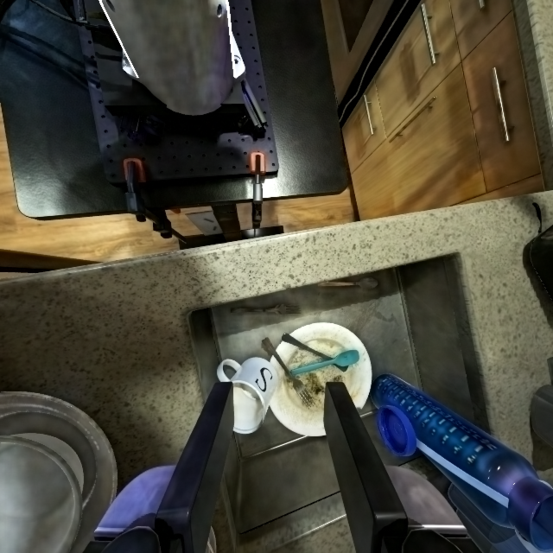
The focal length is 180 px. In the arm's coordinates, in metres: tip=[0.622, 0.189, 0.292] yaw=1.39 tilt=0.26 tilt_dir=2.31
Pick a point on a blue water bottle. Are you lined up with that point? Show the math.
Blue water bottle: at (496, 486)
Going straight down, the gripper lands at: (253, 300)
Error right in the picture ~ 0.313 m
Error up in the picture ~ -0.221 m
Picture right, in the arm's axes = (cos(yaw), sin(yaw)) = (cos(1.39), sin(1.39)) = (0.180, 0.984)
Picture up, in the arm's axes = (-sin(yaw), cos(yaw)) = (-0.984, 0.180)
Move = error right * picture right + error up * picture up = 0.313 * (0.180, 0.984) + (-0.221) * (-0.984, 0.180) = (0.274, 0.268) m
Target = tip + move = (0.622, 0.189) + (0.274, 0.268) = (0.896, 0.457) m
Distance to move = sqrt(0.274**2 + 0.268**2) = 0.383 m
Lined up (within 0.02 m)? 0.383 >= 0.02, so no
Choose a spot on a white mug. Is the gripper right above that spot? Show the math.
White mug: at (249, 383)
Going straight down, the gripper lands at: (253, 300)
Error right in the picture ~ -0.010 m
Error up in the picture ~ -0.136 m
Picture right, in the arm's axes = (cos(yaw), sin(yaw)) = (cos(1.39), sin(1.39)) = (0.180, 0.984)
Picture up, in the arm's axes = (-sin(yaw), cos(yaw)) = (-0.984, 0.180)
Move = error right * picture right + error up * picture up = -0.010 * (0.180, 0.984) + (-0.136) * (-0.984, 0.180) = (0.132, -0.034) m
Target = tip + move = (0.622, 0.189) + (0.132, -0.034) = (0.754, 0.155) m
Distance to move = sqrt(0.132**2 + (-0.034)**2) = 0.136 m
Lined up (within 0.02 m)? 0.136 >= 0.02, so no
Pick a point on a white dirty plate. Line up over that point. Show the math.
White dirty plate: at (341, 338)
Going straight down, the gripper lands at: (253, 300)
Error right in the picture ~ 0.224 m
Error up in the picture ~ -0.097 m
Picture right, in the arm's axes = (cos(yaw), sin(yaw)) = (cos(1.39), sin(1.39)) = (0.180, 0.984)
Picture up, in the arm's axes = (-sin(yaw), cos(yaw)) = (-0.984, 0.180)
Move = error right * picture right + error up * picture up = 0.224 * (0.180, 0.984) + (-0.097) * (-0.984, 0.180) = (0.136, 0.203) m
Target = tip + move = (0.622, 0.189) + (0.136, 0.203) = (0.758, 0.392) m
Distance to move = sqrt(0.136**2 + 0.203**2) = 0.244 m
Lined up before the move (within 0.02 m)? 0.244 >= 0.02, so no
